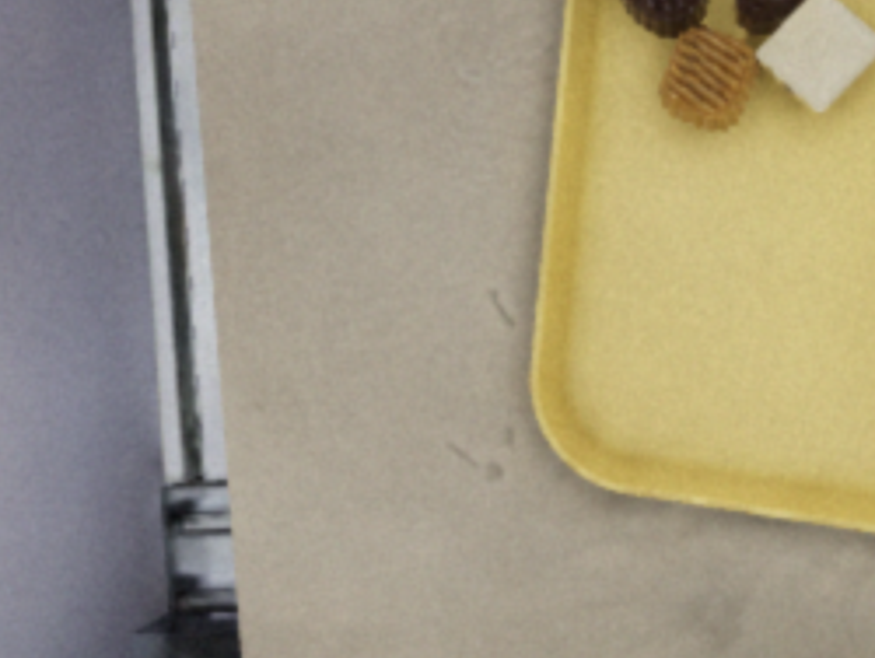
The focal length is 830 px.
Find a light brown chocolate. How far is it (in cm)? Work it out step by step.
Position in the image: (712, 61)
Opposite edges: (690, 122), (727, 35)
Apparent span = √((727 − 690)² + (122 − 35)²) = 95 px
Real span ≈ 2.9 cm
Depth = focal length × real span / apparent span = 830 × 2.9 / 95 = 25.3 cm
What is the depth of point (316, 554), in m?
0.299
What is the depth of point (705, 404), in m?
0.266
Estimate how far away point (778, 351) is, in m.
0.262
